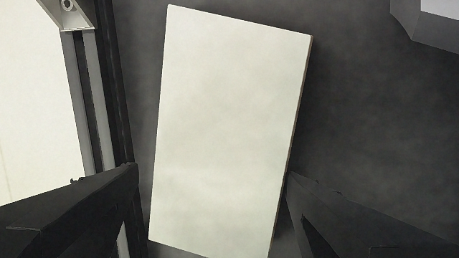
**How far are the tips of the gripper jaws from point column 186, row 154 in centimetres?**
1.6 cm

**Give the lateral move that would center the gripper on point column 321, row 83.
A. left by 5.1 cm B. right by 5.1 cm**
B. right by 5.1 cm

**If the end effector should aim straight at point column 159, row 122, what in-plane move is needed?
A. right by 2.4 cm, then up by 2.1 cm B. left by 2.4 cm, then up by 2.1 cm C. left by 2.4 cm, then down by 2.1 cm D. right by 2.4 cm, then down by 2.1 cm**
B. left by 2.4 cm, then up by 2.1 cm

**Up or down, and how much, to bring the fingers in line with point column 321, row 83 in the wrist camera picture?
A. up by 3.5 cm B. down by 3.5 cm**
A. up by 3.5 cm

**What is the remaining forward travel for the fingers to reach point column 159, row 122 in centimetres?**
1.3 cm

